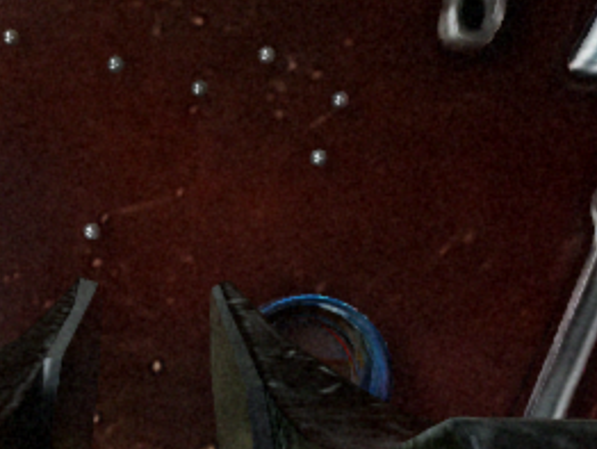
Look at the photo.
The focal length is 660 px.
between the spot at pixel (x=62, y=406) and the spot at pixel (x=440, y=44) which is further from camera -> When the spot at pixel (x=62, y=406) and the spot at pixel (x=440, y=44) are compared by camera distance, the farther is the spot at pixel (x=440, y=44).
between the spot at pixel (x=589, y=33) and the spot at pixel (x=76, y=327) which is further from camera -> When the spot at pixel (x=589, y=33) and the spot at pixel (x=76, y=327) are compared by camera distance, the farther is the spot at pixel (x=589, y=33).
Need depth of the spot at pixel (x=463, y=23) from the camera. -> The range from the camera to the spot at pixel (x=463, y=23) is 198mm.
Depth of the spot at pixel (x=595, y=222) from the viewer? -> The spot at pixel (x=595, y=222) lies at roughly 210mm from the camera.
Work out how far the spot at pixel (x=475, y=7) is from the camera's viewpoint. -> Seen from the camera, the spot at pixel (x=475, y=7) lies at a depth of 203mm.
